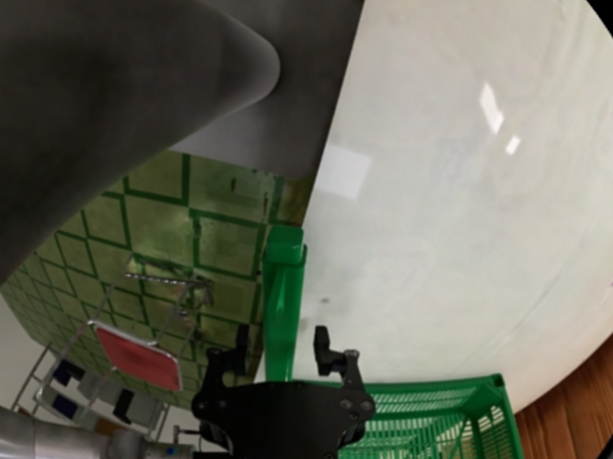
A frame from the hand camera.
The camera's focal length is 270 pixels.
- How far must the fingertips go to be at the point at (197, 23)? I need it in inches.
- 8.8 inches.
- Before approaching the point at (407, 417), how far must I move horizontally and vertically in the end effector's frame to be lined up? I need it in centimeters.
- 14.7 centimeters to the right and 15.4 centimeters down.
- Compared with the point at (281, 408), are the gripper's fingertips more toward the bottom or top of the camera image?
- Top.
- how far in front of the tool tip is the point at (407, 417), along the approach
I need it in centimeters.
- 1.5 centimeters.
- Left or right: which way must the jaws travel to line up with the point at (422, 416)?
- Right.
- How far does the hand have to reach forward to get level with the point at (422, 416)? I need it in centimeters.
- 1.2 centimeters.
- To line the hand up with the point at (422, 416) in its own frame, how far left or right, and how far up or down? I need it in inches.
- 6.6 inches to the right and 6.1 inches down.
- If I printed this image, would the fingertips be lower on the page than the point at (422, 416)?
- No.
